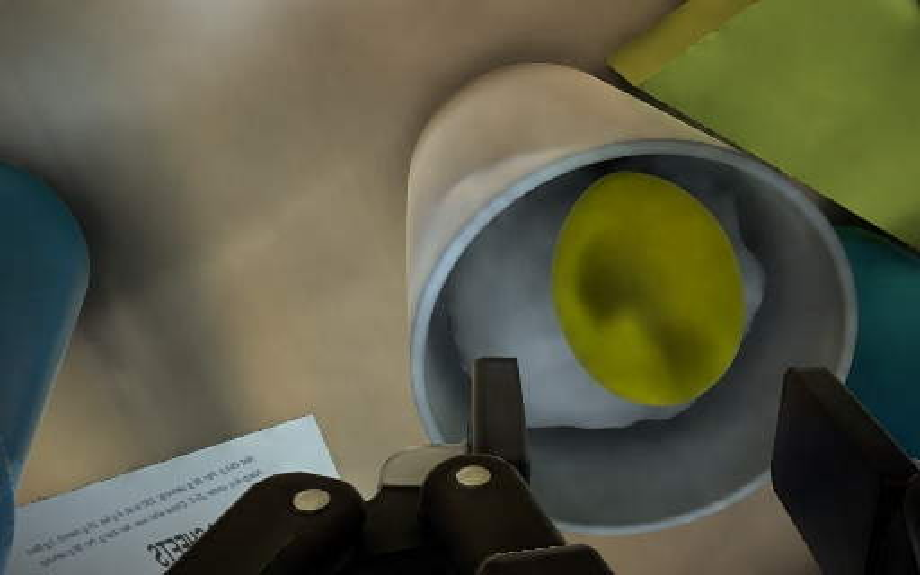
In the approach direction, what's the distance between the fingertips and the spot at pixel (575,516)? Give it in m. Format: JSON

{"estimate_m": 0.044}

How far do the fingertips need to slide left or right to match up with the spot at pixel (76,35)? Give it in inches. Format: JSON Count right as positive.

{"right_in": -5.4}

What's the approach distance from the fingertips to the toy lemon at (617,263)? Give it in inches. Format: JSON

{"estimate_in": 1.2}

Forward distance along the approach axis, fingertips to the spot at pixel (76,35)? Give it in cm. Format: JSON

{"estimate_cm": 13.9}

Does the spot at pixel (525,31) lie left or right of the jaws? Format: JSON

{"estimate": "left"}

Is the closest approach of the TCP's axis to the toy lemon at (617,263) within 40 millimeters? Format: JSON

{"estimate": true}

